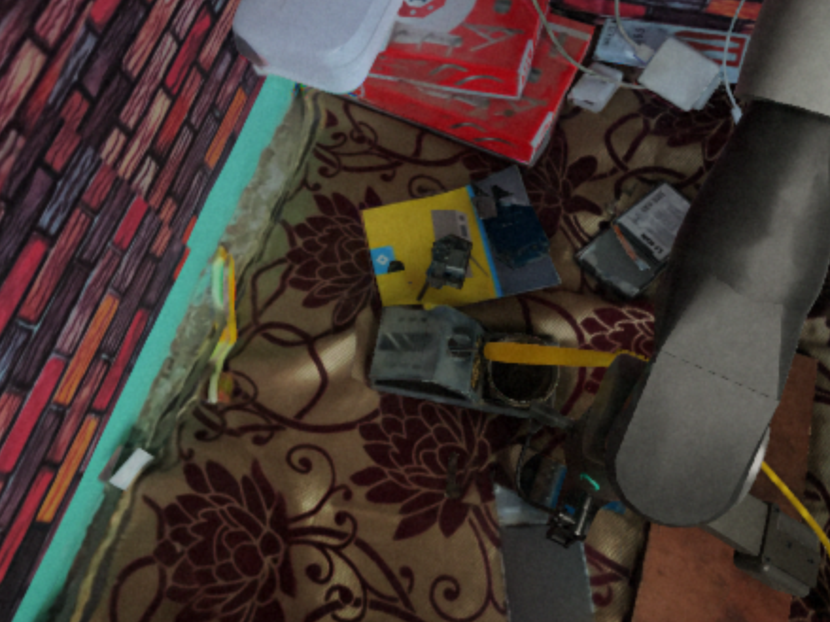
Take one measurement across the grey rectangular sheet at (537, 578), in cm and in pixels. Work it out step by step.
Physical size ≈ 7.2 cm
Edges: (502, 583), (587, 572)
Size in the image = √((587 − 502)² + (583 − 572)²) = 86 px
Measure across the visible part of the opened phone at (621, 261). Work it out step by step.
Physical size ≈ 6.5 cm
Edges: (594, 243), (650, 281)
Size in the image = √((650 − 594)² + (281 − 243)²) = 68 px
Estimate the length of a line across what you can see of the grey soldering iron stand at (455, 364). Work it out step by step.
Physical size ≈ 8.8 cm
Edges: (448, 404), (465, 314)
Size in the image = √((465 − 448)² + (404 − 314)²) = 92 px
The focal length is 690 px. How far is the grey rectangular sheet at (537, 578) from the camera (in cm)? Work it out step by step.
Distance from the camera = focal length × physical size / size in the image = 690 × 7.2 / 86 = 57.8 cm
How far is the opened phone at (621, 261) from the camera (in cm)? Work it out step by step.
Distance from the camera = focal length × physical size / size in the image = 690 × 6.5 / 68 = 66.0 cm
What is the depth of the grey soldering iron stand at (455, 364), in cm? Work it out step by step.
Distance from the camera = focal length × physical size / size in the image = 690 × 8.8 / 92 = 66.0 cm
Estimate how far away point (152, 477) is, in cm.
65.1
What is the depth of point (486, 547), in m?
0.604
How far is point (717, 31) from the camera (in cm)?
78.3
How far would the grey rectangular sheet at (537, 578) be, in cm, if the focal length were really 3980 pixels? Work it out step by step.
Distance from the camera = focal length × physical size / size in the image = 3980 × 7.2 / 86 = 333.2 cm
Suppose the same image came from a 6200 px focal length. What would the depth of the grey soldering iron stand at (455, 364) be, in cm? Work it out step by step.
Distance from the camera = focal length × physical size / size in the image = 6200 × 8.8 / 92 = 593.0 cm
